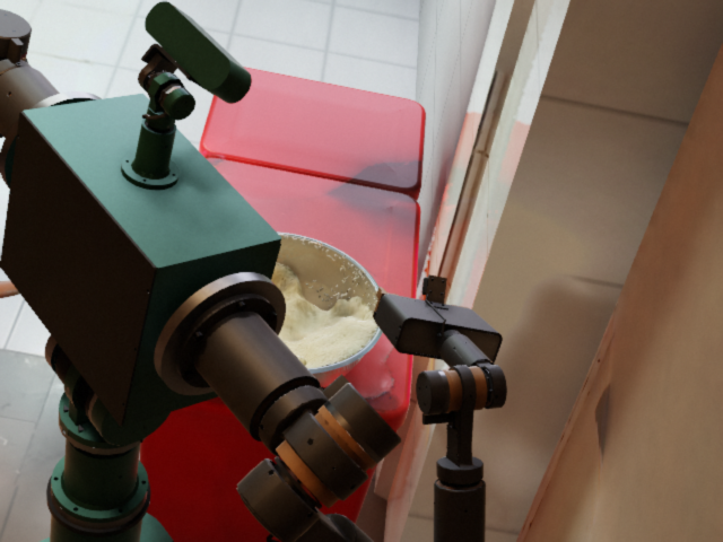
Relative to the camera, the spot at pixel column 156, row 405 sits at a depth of 5.2 ft.
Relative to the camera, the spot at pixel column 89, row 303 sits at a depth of 5.1 ft.
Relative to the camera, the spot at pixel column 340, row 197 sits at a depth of 9.0 ft.
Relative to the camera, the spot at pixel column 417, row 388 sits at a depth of 5.2 ft.
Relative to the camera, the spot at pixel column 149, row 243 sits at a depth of 4.8 ft.
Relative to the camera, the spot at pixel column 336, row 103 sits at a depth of 9.9 ft.
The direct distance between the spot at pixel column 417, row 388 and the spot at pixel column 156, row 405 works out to 1.0 ft.
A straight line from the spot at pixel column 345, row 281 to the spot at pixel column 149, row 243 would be 3.2 ft long.
